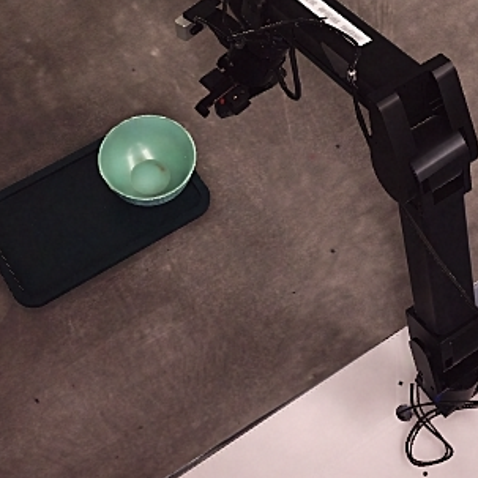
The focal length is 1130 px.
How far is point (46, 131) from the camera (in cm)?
149.2
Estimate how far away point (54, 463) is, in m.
1.269
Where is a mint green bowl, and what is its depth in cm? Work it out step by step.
Location: (161, 147)
Endpoints: (97, 160), (195, 160)
Apparent size = 195 - 97 = 98 px
True size ≈ 12.1 cm
Distance = focal length * true size / apparent size = 1130 * 12.1 / 98 = 139.5 cm
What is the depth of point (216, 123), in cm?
150.7
